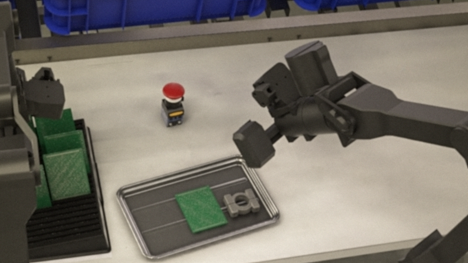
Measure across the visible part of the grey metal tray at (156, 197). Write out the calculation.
Physical size ≈ 23.4 cm
Edges: (129, 225), (263, 184)
Size in the image = √((263 − 129)² + (225 − 184)²) = 140 px
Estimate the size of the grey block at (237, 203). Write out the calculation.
Physical size ≈ 5.0 cm
Edges: (226, 207), (256, 199)
Size in the image = √((256 − 226)² + (207 − 199)²) = 31 px
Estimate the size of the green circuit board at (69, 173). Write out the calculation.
Physical size ≈ 6.0 cm
Edges: (47, 178), (85, 170)
Size in the image = √((85 − 47)² + (178 − 170)²) = 39 px
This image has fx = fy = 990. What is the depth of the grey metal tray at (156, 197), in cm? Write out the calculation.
Depth = focal length × physical size ÷ size in the image = 990 × 23.4 ÷ 140 = 165.5 cm
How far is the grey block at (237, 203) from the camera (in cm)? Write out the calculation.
Depth = focal length × physical size ÷ size in the image = 990 × 5.0 ÷ 31 = 159.7 cm
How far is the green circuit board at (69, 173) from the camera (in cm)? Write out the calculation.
Depth = focal length × physical size ÷ size in the image = 990 × 6.0 ÷ 39 = 152.3 cm
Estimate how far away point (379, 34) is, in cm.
190.8
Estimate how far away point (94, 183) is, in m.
1.566
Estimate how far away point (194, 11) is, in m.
1.818
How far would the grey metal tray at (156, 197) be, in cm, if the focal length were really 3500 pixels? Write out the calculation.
Depth = focal length × physical size ÷ size in the image = 3500 × 23.4 ÷ 140 = 585.0 cm
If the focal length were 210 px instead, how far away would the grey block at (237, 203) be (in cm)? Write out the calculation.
Depth = focal length × physical size ÷ size in the image = 210 × 5.0 ÷ 31 = 33.9 cm
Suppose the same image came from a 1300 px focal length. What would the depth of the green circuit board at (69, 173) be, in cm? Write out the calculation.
Depth = focal length × physical size ÷ size in the image = 1300 × 6.0 ÷ 39 = 200.0 cm
